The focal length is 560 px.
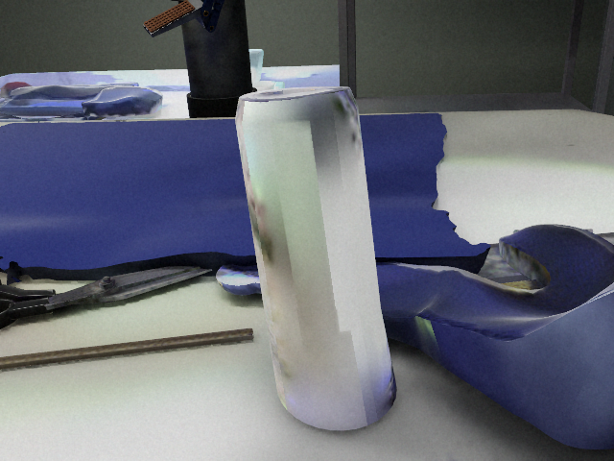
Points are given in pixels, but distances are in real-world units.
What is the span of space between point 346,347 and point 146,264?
251 millimetres

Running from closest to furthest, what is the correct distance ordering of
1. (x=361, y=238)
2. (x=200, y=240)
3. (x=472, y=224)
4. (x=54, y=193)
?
(x=361, y=238) < (x=200, y=240) < (x=472, y=224) < (x=54, y=193)

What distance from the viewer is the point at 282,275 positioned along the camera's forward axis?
0.931 feet

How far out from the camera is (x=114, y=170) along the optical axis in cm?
78.5

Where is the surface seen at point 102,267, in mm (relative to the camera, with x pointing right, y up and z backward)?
(-178, -32, -484)

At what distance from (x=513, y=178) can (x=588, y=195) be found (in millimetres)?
91

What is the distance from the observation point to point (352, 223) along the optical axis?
27.3 centimetres

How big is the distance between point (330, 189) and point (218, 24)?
0.975 m

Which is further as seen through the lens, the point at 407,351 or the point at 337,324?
the point at 407,351

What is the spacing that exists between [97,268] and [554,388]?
14.70 inches

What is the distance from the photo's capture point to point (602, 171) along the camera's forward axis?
0.684 metres

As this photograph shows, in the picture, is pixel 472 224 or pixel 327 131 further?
pixel 472 224

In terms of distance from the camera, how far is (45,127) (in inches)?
42.10

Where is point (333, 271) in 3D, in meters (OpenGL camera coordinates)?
(0.013, -0.020, -0.276)

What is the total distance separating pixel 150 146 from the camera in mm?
896

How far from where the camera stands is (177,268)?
18.94 inches

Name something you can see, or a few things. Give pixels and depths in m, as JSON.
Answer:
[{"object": "thin brown stick", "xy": [51, 358], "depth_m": 0.382}, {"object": "off-white upright roll", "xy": [327, 300], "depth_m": 0.282}, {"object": "black scissors", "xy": [16, 309], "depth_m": 0.430}]

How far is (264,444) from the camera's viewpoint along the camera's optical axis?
307mm
